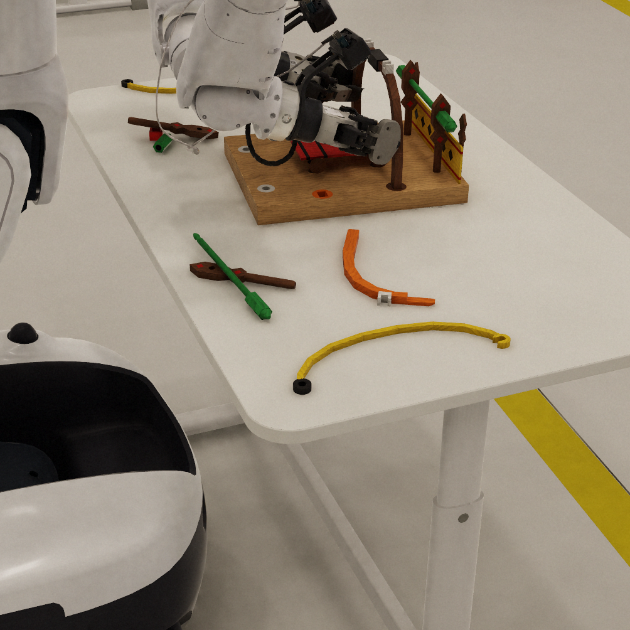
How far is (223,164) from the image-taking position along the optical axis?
1819 millimetres

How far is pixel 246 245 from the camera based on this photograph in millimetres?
1609

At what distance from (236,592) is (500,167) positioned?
2.622ft

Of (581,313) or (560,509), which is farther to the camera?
(560,509)

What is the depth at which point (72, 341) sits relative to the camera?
201.5 cm

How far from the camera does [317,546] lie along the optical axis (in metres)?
2.107

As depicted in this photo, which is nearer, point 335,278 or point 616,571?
point 335,278

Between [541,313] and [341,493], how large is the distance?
848mm

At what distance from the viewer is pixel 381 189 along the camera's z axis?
168.8 cm

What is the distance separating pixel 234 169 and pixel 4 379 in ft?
1.617

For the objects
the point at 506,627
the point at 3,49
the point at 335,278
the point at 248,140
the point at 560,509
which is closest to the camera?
the point at 3,49

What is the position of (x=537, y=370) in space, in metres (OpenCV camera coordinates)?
(0.245, 0.061, 1.370)

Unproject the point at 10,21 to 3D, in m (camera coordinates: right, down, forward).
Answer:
(-0.345, -0.334, 1.413)

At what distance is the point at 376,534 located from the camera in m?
2.133

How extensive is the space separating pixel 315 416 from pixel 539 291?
1.241 ft

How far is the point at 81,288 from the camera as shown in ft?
9.329

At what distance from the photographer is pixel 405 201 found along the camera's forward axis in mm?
1690
